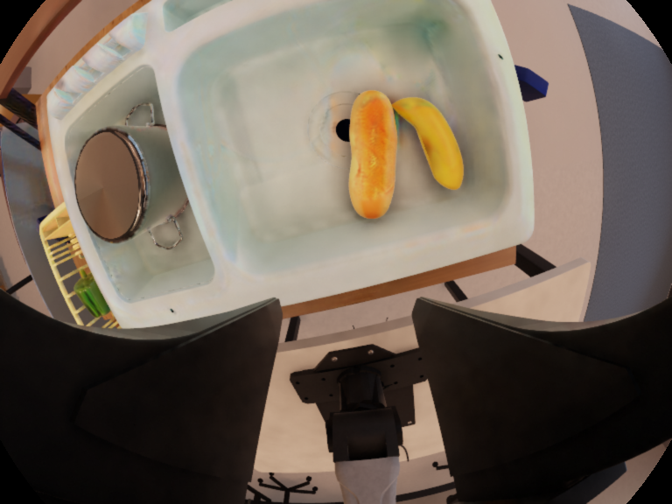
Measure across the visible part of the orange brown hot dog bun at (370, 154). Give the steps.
True size ≈ 3.3 cm
Edges: (351, 154), (396, 154)
Apparent size = 396 − 351 = 45 px
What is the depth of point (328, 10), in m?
0.12
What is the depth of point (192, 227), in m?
0.21
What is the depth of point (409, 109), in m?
0.17
